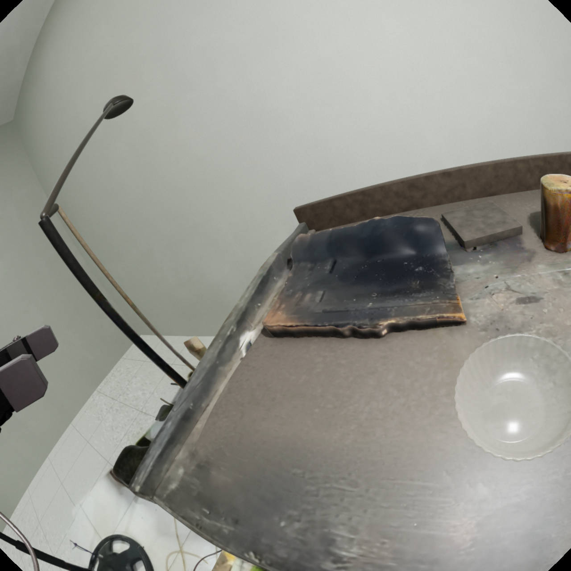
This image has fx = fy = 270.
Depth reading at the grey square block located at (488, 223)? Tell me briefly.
About 280 millimetres from the camera.

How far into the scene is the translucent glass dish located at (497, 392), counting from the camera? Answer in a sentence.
The camera is 137 millimetres from the translucent glass dish located at (497, 392).

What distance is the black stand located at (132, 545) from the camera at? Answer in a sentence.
I'd estimate 606 millimetres.

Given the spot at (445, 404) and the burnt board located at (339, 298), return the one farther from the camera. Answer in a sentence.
The burnt board located at (339, 298) sits farther back.

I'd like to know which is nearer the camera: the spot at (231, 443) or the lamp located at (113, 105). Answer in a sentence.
The spot at (231, 443) is nearer.

